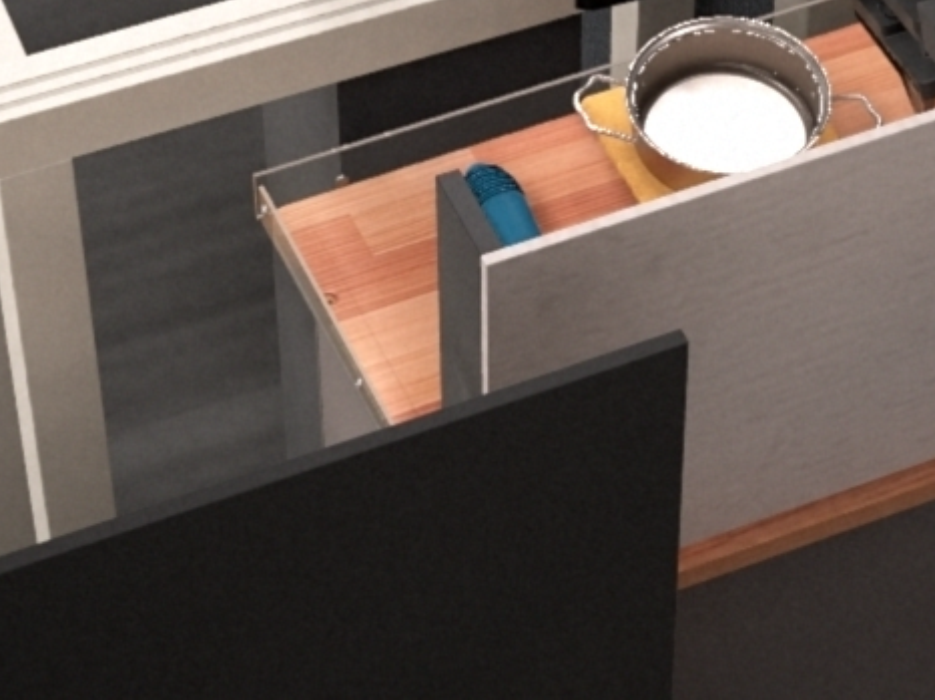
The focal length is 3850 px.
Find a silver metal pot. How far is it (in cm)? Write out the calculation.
Location: (783, 95)
Edge pixels: (600, 134), (820, 62)
Size in the image = sqrt((820 - 600)**2 + (134 - 62)**2) = 231 px
True size ~ 11.6 cm
Distance = focal length * true size / size in the image = 3850 * 11.6 / 231 = 193.3 cm
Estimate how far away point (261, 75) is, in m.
1.978
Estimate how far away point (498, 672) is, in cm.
150.1
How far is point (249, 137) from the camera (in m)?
2.948
